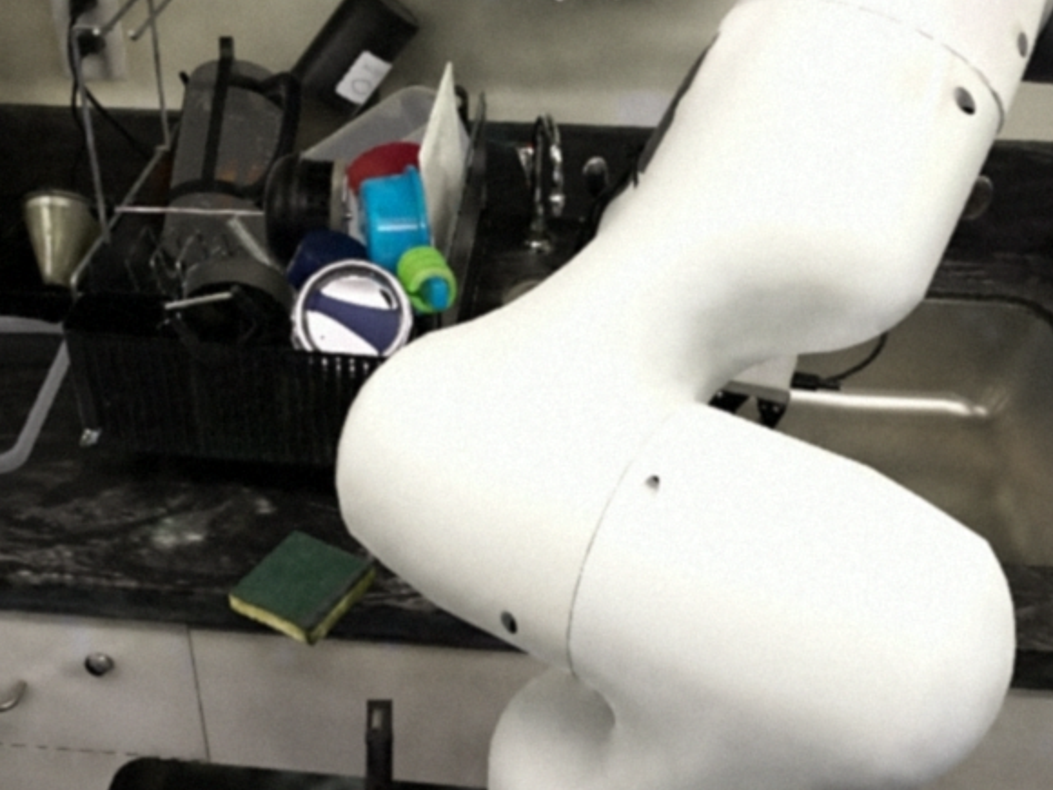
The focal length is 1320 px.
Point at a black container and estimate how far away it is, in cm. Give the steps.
Pixel: (365, 15)
Opposite edges: (307, 47), (370, 94)
Size in pixels = √((370 − 307)² + (94 − 47)²) = 79 px
True size ≈ 7.3 cm
Distance = focal length × true size ÷ size in pixels = 1320 × 7.3 ÷ 79 = 122.0 cm
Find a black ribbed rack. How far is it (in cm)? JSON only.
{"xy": [196, 424], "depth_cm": 100.3}
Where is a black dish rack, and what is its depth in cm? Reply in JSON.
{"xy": [133, 260], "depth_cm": 114.5}
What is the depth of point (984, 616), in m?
0.406
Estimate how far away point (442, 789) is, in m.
0.868
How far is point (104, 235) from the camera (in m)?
1.059
